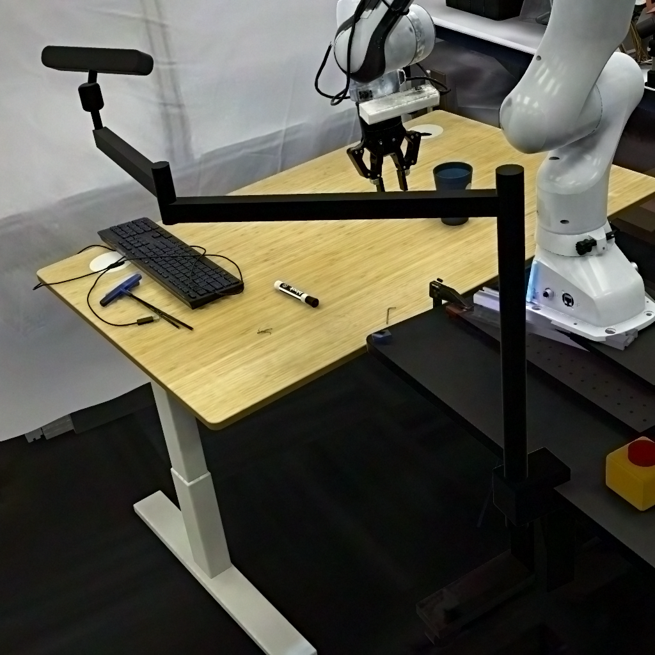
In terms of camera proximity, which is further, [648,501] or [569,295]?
[569,295]

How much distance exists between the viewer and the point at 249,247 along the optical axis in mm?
2135

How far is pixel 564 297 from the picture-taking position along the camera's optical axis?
154.6cm

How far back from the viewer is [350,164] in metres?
2.46

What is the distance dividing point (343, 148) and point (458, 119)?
33.6 centimetres

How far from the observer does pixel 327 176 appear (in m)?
2.41

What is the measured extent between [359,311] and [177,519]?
887 millimetres

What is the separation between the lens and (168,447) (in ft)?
6.92

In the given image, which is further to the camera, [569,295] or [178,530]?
[178,530]

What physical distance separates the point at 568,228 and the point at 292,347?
55.3 cm

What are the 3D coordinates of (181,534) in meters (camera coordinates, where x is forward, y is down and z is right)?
(2.390, 0.511, -0.359)

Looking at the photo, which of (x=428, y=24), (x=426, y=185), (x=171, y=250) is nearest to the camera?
(x=428, y=24)

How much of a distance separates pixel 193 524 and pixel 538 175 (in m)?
1.14

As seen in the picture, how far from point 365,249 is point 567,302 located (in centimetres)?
61.8

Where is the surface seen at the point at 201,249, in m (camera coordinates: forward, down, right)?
(2.150, -0.173, -0.280)

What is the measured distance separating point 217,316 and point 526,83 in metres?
0.79

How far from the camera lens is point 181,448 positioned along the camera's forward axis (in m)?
2.05

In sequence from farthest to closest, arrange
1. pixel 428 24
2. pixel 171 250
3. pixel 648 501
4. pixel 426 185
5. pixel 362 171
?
pixel 426 185
pixel 171 250
pixel 362 171
pixel 428 24
pixel 648 501

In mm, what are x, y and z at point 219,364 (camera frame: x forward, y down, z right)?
(1760, 68, -197)

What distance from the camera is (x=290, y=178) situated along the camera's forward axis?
242.5cm

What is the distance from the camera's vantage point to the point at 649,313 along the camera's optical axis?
1535 millimetres

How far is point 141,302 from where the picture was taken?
77.18 inches

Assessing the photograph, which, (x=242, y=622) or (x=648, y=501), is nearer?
(x=648, y=501)
